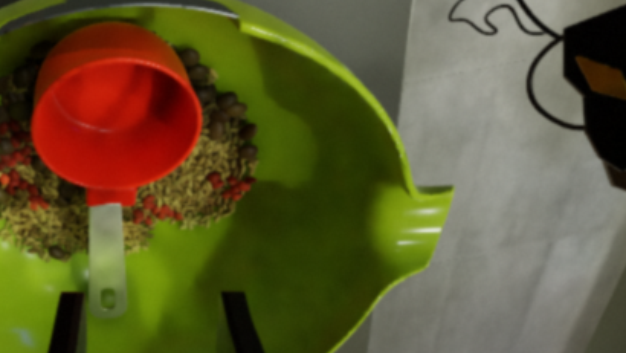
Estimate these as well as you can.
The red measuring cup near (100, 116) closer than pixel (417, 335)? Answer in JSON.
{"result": true}
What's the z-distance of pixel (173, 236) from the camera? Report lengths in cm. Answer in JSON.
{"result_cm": 27.0}
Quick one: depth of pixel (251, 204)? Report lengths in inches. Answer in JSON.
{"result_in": 10.4}
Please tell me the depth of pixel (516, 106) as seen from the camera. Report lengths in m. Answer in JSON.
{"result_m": 1.547}
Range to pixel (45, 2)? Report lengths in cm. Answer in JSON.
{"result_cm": 13.1}
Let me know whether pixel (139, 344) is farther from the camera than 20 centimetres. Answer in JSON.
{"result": true}
